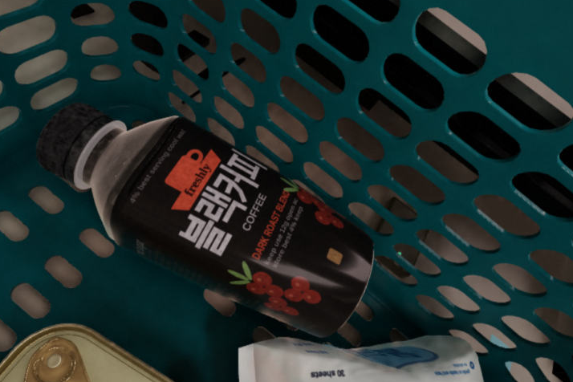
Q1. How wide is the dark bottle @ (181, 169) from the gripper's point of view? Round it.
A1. ~7 cm

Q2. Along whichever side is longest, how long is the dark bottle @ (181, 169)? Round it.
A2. ~15 cm

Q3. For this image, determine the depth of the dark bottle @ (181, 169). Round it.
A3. ~15 cm

